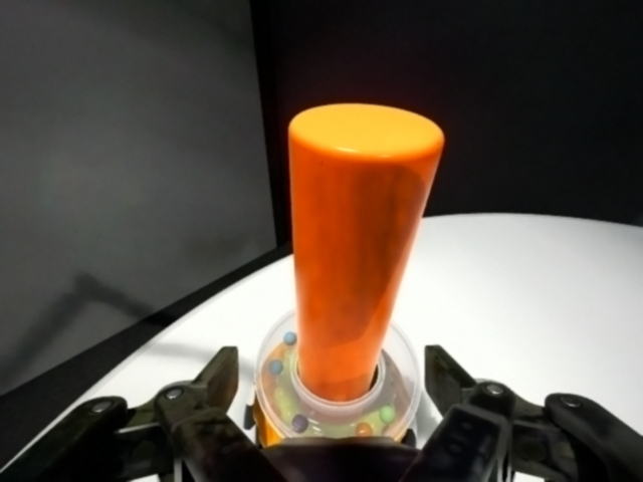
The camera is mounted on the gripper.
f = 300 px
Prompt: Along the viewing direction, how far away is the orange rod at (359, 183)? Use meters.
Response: 0.066

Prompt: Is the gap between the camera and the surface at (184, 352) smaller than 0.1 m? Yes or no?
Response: No.

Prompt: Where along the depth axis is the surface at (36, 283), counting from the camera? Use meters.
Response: 1.174

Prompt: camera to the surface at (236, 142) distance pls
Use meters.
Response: 1.508

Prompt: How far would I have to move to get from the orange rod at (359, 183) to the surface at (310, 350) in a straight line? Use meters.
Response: 0.077

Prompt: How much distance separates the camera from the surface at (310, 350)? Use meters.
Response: 0.117

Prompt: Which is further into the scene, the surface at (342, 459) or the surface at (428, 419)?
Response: surface at (428, 419)

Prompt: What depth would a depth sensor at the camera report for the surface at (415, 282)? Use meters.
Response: 0.298

